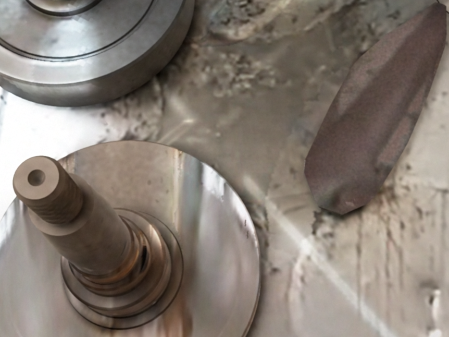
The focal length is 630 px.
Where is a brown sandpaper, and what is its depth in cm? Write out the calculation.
Position in the image: (412, 58)
Edge pixels: (341, 85), (416, 123)
Size in the image = sqrt((416 - 341)^2 + (123 - 85)^2) = 84 px
Real size ≈ 3.4 cm
Distance = focal length * real size / size in the image = 630 * 3.4 / 84 = 25.5 cm
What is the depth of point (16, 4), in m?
0.254
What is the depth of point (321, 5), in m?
0.272
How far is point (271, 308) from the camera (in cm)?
24.0
